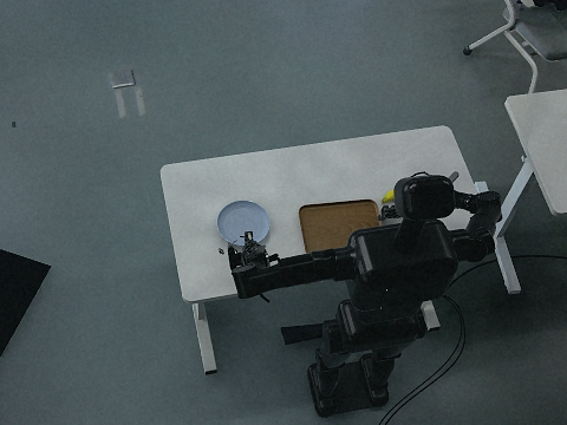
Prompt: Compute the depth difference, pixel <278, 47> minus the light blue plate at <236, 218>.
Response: I'd say 149 cm.

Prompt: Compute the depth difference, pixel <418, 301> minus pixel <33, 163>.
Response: I'd say -150 cm.

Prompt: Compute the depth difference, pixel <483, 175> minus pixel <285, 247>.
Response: I'd say 117 cm.

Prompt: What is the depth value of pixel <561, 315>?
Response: The camera is 385 cm from pixel <561, 315>.

